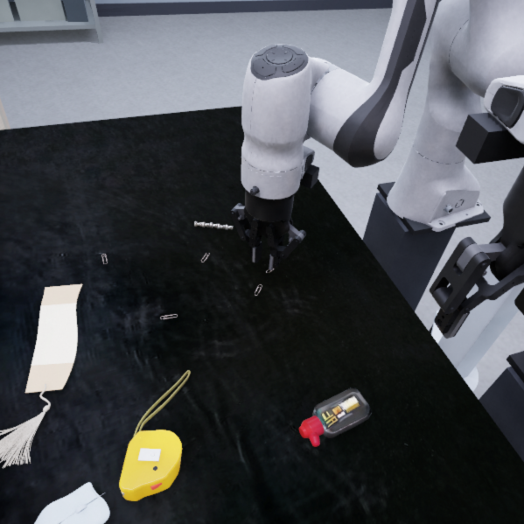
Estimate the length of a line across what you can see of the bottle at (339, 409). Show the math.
Actual size: about 5.1 cm
Edges: (333, 396), (349, 428)
Size in pixels = sqrt((349 - 333)^2 + (428 - 396)^2) = 36 px
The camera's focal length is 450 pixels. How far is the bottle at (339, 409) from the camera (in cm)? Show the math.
Depth = focal length * actual size / size in pixels = 450 * 5.1 / 36 = 63.8 cm
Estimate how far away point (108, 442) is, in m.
0.61
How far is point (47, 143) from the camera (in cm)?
103.0
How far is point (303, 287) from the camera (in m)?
0.83
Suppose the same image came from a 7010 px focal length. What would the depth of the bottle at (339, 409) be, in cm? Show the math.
Depth = focal length * actual size / size in pixels = 7010 * 5.1 / 36 = 993.1 cm
